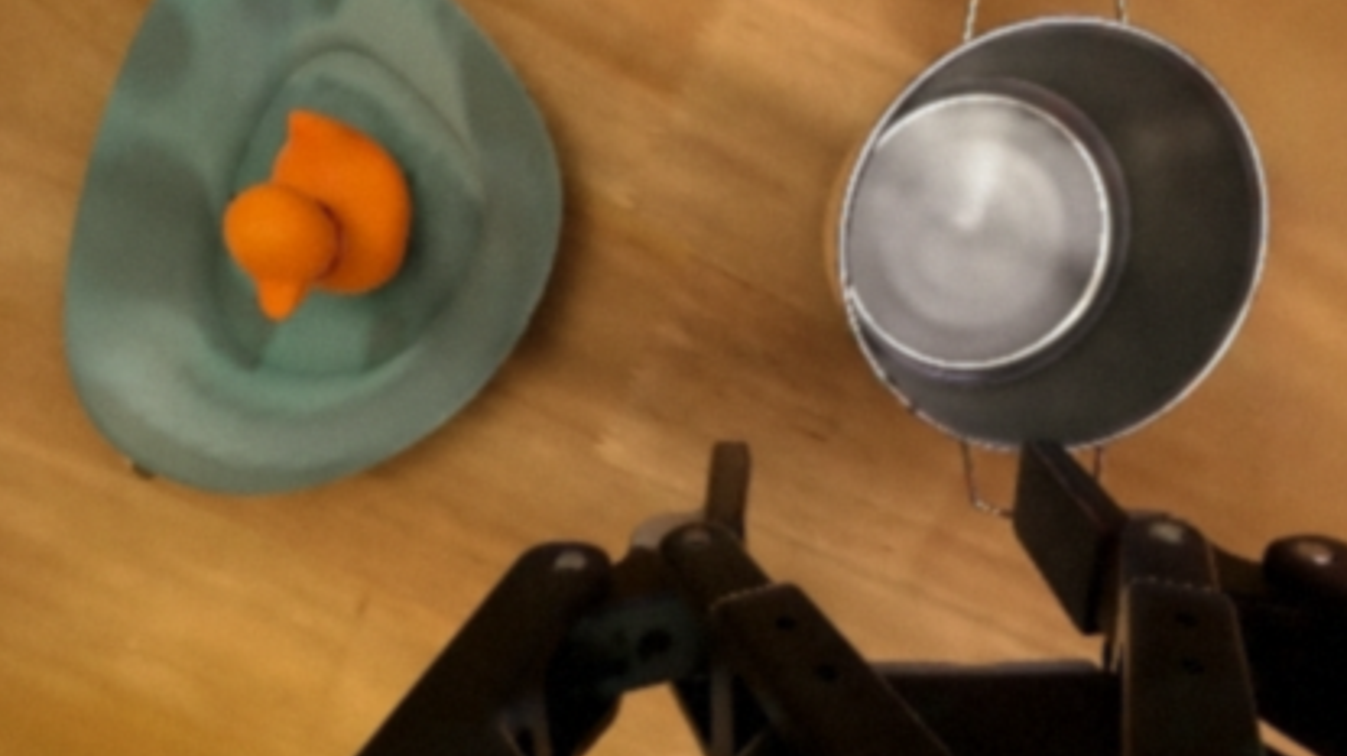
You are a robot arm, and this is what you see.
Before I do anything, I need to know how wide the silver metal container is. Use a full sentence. Width-wise, the silver metal container comes in at 0.095 meters.
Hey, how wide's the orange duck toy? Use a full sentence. The estimated width of the orange duck toy is 0.043 meters.
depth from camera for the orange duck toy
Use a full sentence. The distance from the camera to the orange duck toy comes out to 0.218 meters.
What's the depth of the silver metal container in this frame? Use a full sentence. The z-distance from the camera to the silver metal container is 0.231 meters.
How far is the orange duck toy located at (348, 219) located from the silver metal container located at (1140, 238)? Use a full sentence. Measured in 3D, the distance from the orange duck toy located at (348, 219) to the silver metal container located at (1140, 238) is 0.220 meters.
